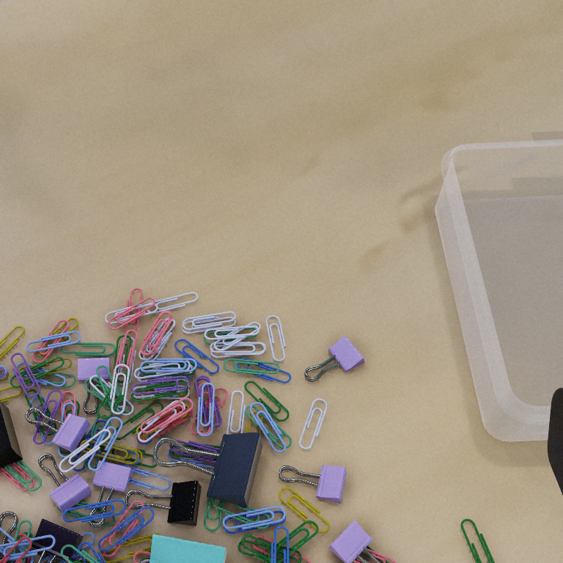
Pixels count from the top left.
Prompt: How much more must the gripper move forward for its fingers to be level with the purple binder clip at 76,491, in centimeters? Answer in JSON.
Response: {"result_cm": 25.3}

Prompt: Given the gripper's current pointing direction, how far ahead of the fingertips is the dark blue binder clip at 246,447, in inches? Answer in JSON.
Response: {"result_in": 10.3}

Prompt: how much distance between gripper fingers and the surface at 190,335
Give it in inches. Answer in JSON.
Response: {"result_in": 13.4}

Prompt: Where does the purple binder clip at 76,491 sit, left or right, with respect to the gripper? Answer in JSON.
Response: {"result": "left"}

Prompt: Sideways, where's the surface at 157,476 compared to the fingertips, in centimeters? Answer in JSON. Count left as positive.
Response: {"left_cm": 3.6}

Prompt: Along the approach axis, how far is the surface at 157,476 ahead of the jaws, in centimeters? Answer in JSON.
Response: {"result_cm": 26.4}

